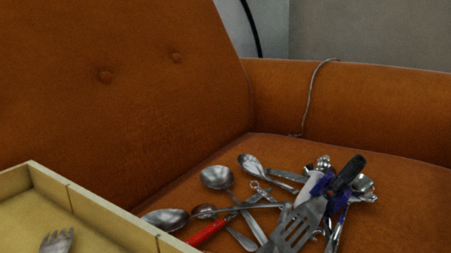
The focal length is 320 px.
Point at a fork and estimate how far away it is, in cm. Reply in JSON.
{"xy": [46, 249], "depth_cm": 28.5}
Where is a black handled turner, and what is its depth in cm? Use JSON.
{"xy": [328, 192], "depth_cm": 48.5}
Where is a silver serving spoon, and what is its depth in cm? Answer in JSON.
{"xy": [222, 174], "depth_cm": 62.5}
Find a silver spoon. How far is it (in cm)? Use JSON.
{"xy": [256, 168], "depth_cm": 63.7}
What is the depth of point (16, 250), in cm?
30.4
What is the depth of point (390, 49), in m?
0.858
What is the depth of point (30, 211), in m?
0.364
